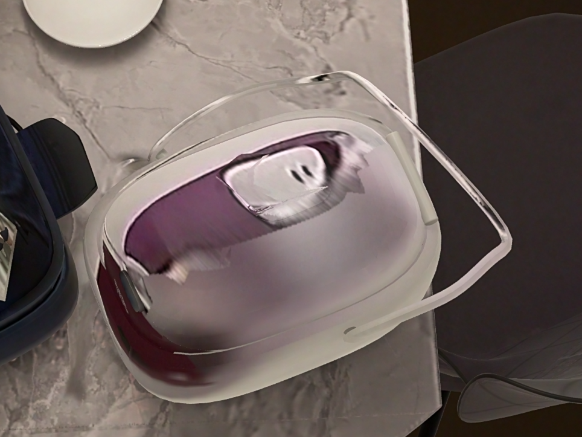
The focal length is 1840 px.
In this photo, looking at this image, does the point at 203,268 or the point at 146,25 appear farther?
the point at 146,25

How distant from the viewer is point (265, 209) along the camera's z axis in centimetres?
165.9

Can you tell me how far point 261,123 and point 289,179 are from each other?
0.352 ft

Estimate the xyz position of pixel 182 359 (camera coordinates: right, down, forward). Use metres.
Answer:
(-0.099, 0.129, 1.684)

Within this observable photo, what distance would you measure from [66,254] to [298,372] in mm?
255

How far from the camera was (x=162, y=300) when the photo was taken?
165.2cm

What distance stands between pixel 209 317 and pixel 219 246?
65mm

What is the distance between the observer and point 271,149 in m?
1.690

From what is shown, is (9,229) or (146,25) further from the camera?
(146,25)

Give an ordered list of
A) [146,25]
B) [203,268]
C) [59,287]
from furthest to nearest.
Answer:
[146,25] > [59,287] > [203,268]

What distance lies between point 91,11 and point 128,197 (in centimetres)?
34.5

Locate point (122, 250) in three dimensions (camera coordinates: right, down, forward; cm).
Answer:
(-15.3, 2.9, 167.2)

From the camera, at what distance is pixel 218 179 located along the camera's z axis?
1.674 m

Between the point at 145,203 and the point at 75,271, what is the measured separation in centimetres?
17.5

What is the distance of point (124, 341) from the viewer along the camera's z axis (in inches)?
66.87

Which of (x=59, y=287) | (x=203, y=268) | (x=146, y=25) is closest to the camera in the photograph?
(x=203, y=268)

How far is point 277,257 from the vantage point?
5.432ft

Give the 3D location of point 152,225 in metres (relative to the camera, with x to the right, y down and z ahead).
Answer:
(-0.125, 0.006, 1.660)

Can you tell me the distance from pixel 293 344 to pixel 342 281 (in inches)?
3.09

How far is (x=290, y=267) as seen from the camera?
5.440 ft

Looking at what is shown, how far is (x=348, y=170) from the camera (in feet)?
5.511

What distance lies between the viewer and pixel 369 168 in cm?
168.8
